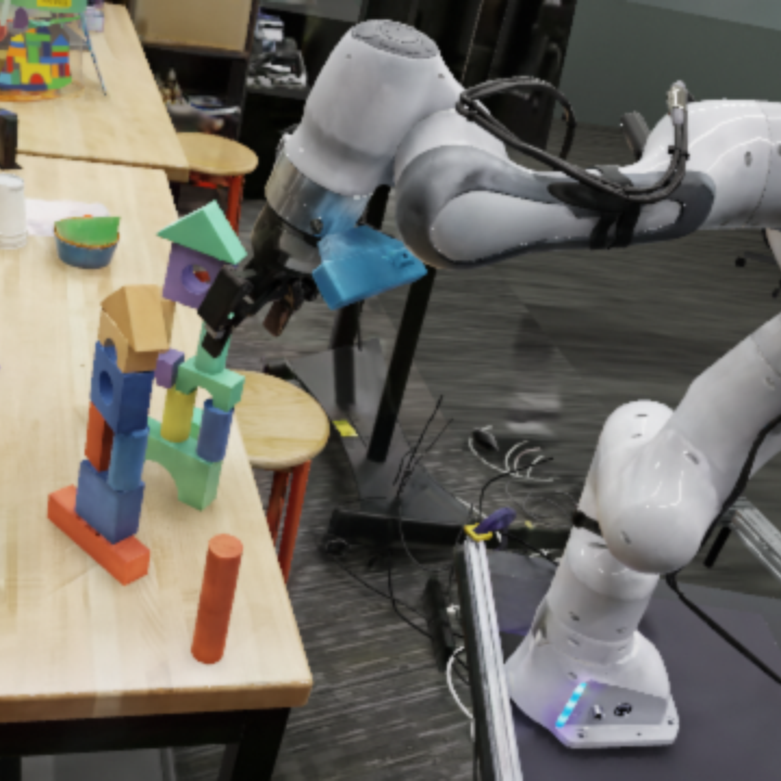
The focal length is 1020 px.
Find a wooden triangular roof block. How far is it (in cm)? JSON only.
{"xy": [144, 302], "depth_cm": 105.8}
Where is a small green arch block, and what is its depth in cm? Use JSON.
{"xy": [189, 380], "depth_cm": 126.5}
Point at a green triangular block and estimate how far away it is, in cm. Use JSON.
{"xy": [213, 226], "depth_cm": 117.3}
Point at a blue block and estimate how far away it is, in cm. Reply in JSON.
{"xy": [98, 506], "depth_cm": 118.3}
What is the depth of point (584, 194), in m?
0.79
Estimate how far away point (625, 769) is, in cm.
124.1
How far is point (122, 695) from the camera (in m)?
1.06
